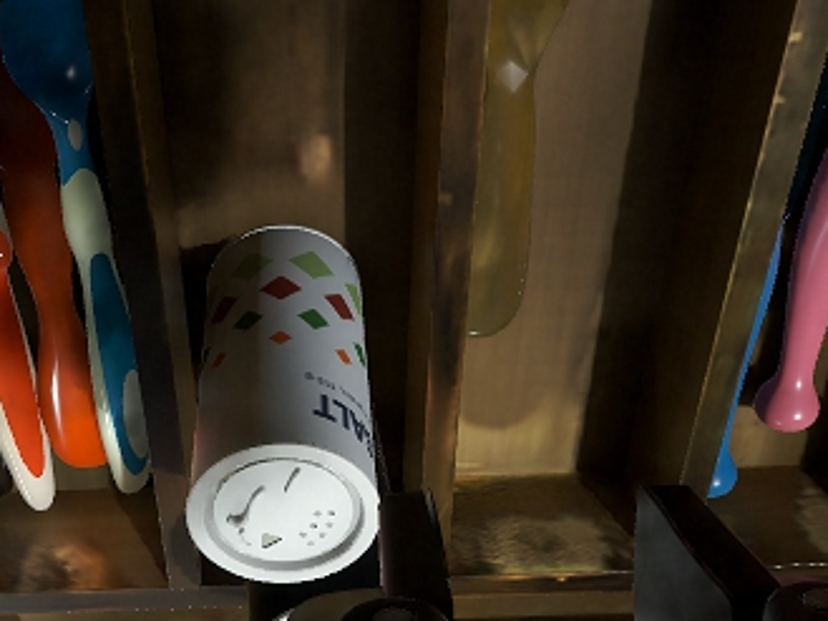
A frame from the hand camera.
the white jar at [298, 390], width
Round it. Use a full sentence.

From the image, the width of the white jar at [298, 390] is estimated at 0.04 meters.

